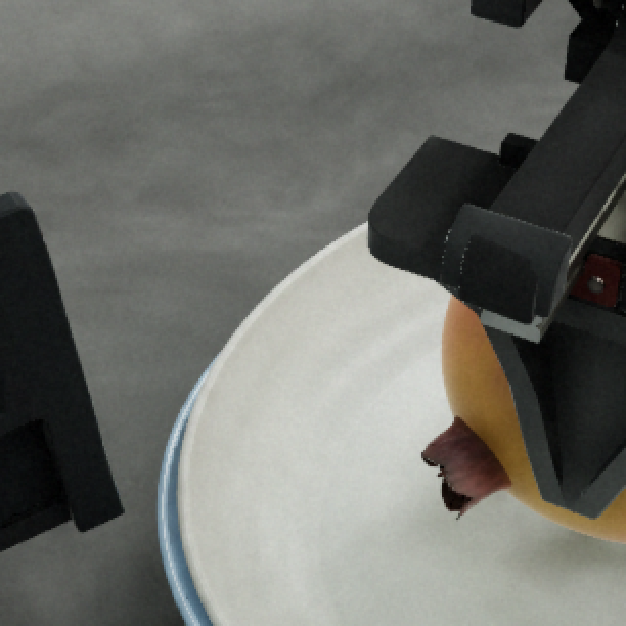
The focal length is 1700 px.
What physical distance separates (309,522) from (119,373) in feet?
0.318

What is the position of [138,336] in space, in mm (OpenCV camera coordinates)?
(-47, 6, 460)

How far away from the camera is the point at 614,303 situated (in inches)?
9.25

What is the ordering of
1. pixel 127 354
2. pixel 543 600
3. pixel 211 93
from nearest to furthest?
pixel 543 600 → pixel 127 354 → pixel 211 93

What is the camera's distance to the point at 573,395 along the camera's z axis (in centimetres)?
28.9

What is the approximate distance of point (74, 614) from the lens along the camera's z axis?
1.259 feet

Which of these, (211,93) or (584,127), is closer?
(584,127)

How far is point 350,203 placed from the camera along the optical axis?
499mm

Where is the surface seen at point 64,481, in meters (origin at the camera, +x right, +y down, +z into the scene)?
(-0.049, 0.033, 0.334)

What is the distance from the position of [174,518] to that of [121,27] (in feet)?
0.949

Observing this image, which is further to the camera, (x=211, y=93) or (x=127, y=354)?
(x=211, y=93)

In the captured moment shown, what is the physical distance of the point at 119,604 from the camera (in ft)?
1.263

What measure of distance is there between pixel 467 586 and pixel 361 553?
2.5cm

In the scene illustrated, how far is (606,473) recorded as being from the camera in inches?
11.51

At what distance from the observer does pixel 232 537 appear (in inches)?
14.13

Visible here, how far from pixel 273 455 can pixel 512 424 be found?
0.089 metres

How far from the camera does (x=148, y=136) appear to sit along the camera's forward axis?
541mm

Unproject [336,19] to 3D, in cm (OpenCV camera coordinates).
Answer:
(0.8, -10.2, 58.7)

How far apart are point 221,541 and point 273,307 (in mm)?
65

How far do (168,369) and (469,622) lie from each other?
135mm

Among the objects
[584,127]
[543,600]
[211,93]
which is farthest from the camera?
[211,93]

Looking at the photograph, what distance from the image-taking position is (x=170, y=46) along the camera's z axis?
585 mm
